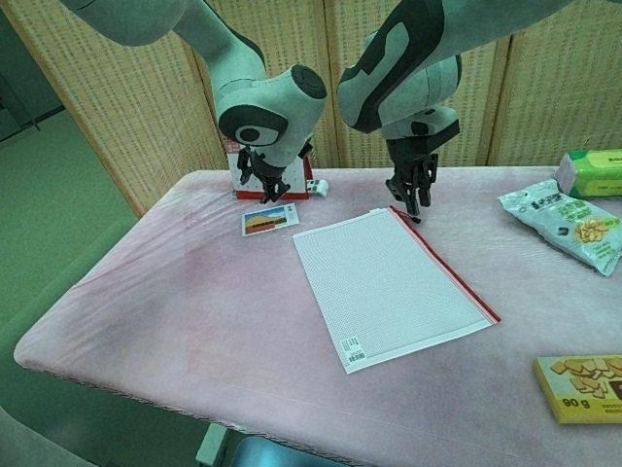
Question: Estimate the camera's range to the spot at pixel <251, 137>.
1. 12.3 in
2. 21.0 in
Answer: 2.

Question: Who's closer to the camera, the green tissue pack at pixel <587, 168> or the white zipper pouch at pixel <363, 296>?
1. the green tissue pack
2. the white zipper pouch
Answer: 2.

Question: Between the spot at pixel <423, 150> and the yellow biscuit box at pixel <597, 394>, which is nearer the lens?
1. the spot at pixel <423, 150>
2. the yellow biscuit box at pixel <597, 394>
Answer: 2.

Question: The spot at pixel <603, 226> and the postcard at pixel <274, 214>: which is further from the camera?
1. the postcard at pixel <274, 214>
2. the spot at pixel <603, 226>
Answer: 1.

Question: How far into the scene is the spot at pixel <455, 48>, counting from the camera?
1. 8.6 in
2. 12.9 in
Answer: 2.

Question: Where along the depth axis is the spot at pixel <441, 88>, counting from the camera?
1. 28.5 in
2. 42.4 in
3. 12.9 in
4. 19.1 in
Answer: 4.

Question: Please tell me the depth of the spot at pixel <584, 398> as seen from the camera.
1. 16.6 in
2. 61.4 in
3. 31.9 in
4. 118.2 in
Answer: 1.

